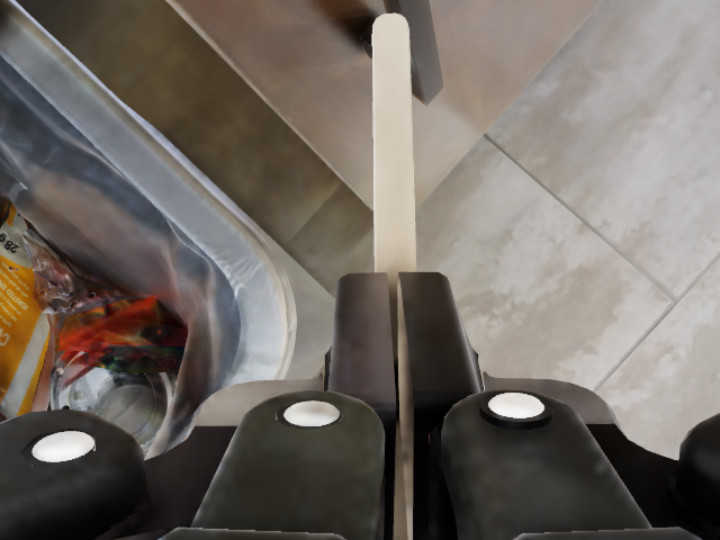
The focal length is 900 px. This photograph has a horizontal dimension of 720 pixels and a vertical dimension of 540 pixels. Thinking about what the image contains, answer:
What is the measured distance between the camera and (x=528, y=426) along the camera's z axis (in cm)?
7.0

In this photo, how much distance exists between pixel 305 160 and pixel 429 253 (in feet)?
0.539

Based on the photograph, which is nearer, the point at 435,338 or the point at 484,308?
the point at 435,338

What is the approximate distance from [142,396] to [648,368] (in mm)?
516

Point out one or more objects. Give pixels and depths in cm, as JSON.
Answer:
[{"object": "orange snack bag", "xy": [0, 336], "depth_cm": 58.0}]

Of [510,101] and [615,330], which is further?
[615,330]

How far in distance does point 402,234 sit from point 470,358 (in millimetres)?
38

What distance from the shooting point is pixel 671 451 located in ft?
2.899

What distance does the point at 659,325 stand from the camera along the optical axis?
89.2 cm

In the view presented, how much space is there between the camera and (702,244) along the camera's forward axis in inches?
35.07

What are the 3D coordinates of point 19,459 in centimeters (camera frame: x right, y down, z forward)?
(-2.5, 1.4, 6.6)

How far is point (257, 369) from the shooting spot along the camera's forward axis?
382mm

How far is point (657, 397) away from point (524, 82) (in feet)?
1.116

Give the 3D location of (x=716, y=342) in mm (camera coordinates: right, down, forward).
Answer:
(352, 72, 884)

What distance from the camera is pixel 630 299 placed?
0.897 meters

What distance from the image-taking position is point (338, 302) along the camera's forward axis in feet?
0.346

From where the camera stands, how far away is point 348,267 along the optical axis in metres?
0.936

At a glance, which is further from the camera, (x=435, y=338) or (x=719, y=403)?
(x=719, y=403)
